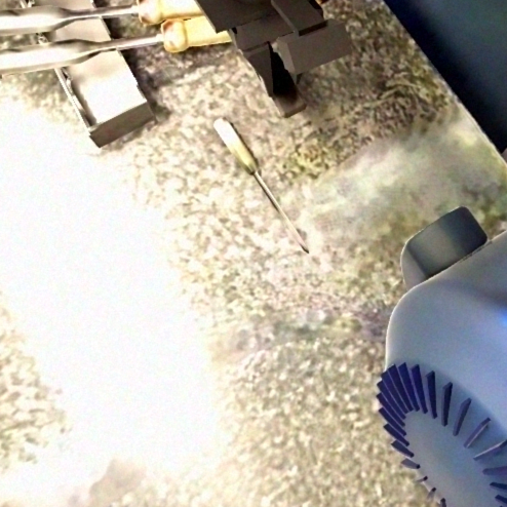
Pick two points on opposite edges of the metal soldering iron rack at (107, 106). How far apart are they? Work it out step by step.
Actual size ≈ 6.1 cm
Edges: (75, 109), (134, 78)
Size in pixels = √((134 − 75)² + (109 − 78)²) = 67 px
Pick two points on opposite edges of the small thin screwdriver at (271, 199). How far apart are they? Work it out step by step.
Actual size ≈ 15.0 cm
Edges: (218, 119), (307, 253)
Size in pixels = √((307 − 218)² + (253 − 119)²) = 161 px
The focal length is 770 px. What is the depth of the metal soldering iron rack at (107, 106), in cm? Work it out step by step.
Distance from the camera = focal length × actual size / size in pixels = 770 × 6.1 / 67 = 70.1 cm
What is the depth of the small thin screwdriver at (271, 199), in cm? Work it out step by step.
Distance from the camera = focal length × actual size / size in pixels = 770 × 15.0 / 161 = 71.7 cm
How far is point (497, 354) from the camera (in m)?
0.416
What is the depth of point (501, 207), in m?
0.715
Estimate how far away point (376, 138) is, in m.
0.729
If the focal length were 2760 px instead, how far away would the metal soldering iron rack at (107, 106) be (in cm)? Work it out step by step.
Distance from the camera = focal length × actual size / size in pixels = 2760 × 6.1 / 67 = 251.3 cm
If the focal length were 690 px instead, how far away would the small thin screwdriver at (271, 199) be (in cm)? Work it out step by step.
Distance from the camera = focal length × actual size / size in pixels = 690 × 15.0 / 161 = 64.3 cm
